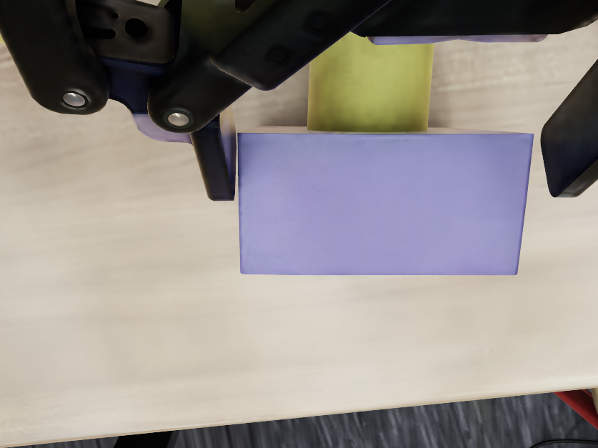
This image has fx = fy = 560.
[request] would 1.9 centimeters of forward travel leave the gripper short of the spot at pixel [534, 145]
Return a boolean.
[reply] True
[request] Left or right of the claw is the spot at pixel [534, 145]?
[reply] Right.
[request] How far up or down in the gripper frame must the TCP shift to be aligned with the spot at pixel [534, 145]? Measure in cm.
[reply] 3.8 centimeters up.
